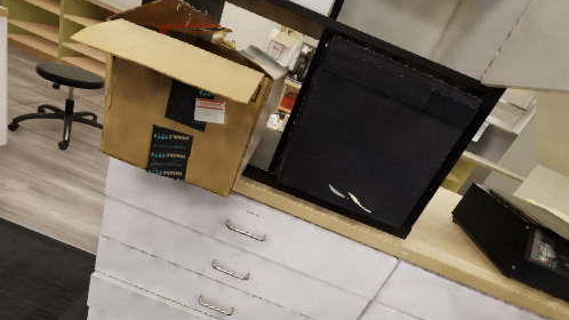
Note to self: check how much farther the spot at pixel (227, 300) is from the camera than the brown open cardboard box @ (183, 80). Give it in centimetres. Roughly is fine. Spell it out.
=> Forty-six centimetres.
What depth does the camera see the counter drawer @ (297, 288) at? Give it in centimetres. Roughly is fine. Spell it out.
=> Seventy-six centimetres.
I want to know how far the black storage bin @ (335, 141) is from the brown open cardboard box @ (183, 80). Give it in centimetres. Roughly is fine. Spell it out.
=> Thirty-six centimetres.
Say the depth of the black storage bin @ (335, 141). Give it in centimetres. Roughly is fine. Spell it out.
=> Sixty-one centimetres.
